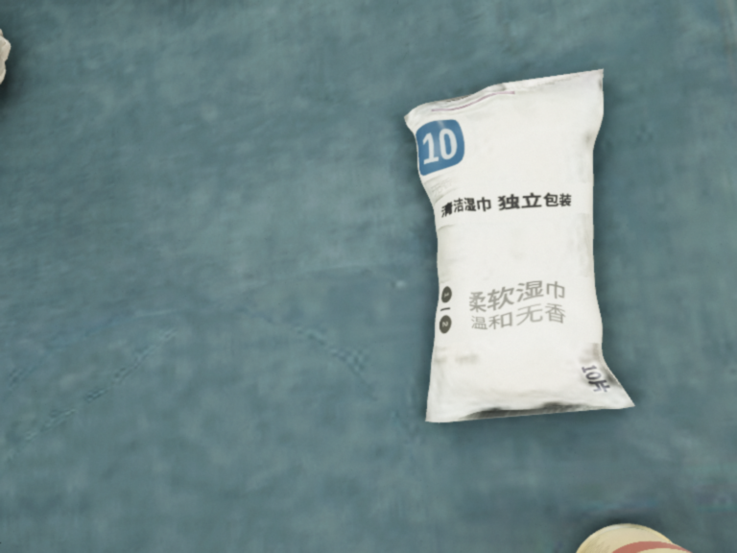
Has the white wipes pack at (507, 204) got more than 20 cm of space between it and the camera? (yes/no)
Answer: Yes.
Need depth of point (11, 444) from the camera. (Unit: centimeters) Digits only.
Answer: 52.5
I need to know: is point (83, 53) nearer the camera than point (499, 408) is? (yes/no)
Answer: No.
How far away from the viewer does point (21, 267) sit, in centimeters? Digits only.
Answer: 55.1
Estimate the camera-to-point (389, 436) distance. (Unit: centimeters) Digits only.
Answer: 48.8
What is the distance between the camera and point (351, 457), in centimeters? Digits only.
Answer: 48.9
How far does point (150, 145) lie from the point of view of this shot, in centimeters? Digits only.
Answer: 55.5
